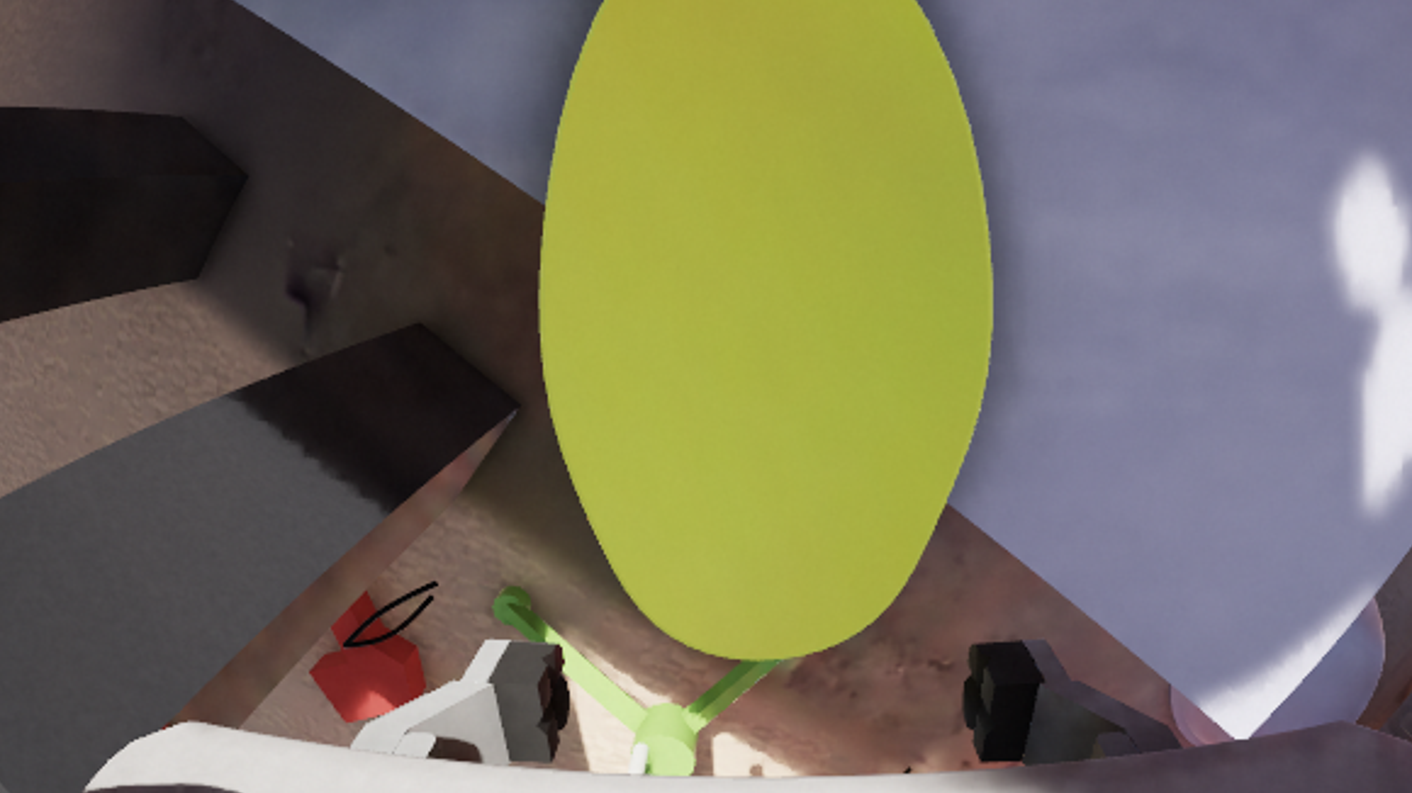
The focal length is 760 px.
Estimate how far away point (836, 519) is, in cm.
15.9
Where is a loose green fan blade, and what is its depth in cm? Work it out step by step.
Position in the image: (775, 448)
Endpoints: (541, 282), (993, 282)
Size in pixels = 993 - 541 = 452 px
Actual size ≈ 8.4 cm
Distance from the camera = focal length × actual size / size in pixels = 760 × 8.4 / 452 = 14.1 cm
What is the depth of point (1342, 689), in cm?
74.4
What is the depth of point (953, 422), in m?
0.146
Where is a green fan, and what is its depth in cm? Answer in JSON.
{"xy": [668, 743], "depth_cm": 71.5}
